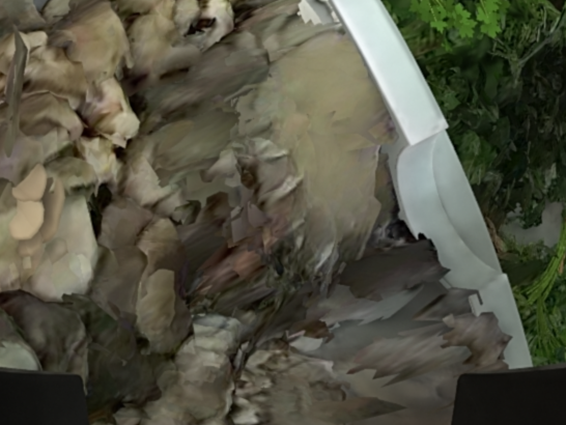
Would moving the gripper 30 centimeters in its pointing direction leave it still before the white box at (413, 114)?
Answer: Nope
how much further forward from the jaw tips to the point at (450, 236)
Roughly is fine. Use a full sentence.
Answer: The forward offset of the point at (450, 236) from the gripper's fingertips along the tool axis is 18 centimeters.
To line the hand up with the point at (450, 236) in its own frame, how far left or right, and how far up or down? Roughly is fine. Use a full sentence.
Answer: To center the point at (450, 236) on the tool axis, the gripper moves 12 centimeters to the right and 2 centimeters up.
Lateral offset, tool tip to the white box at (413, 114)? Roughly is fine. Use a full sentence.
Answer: Compared with the fingertips, the white box at (413, 114) sits off to the side by 8 centimeters to the right.
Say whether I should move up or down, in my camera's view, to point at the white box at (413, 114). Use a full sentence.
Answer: Pointing the TCP at the white box at (413, 114) means moving it in the image up.
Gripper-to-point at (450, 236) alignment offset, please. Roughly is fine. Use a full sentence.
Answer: Getting the TCP in line with the point at (450, 236) takes 12 centimeters to the right and 2 centimeters up.
